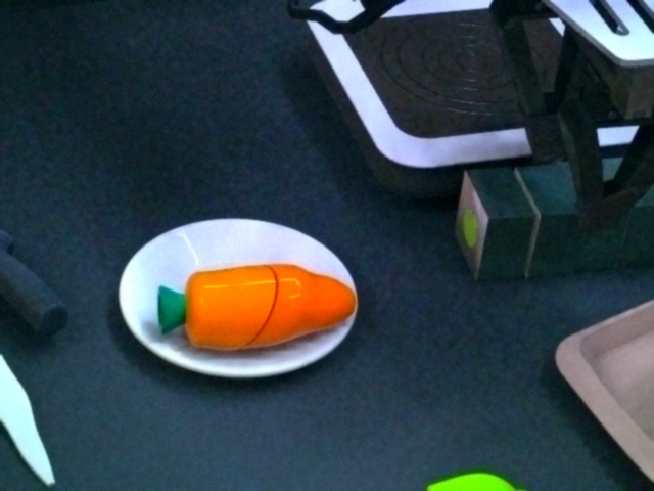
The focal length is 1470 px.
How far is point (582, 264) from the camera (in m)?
0.67
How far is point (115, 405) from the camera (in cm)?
58.2
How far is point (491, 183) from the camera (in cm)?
65.4
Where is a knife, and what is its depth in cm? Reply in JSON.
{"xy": [22, 425], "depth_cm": 56.4}
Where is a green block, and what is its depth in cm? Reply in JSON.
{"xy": [486, 241], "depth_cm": 64.3}
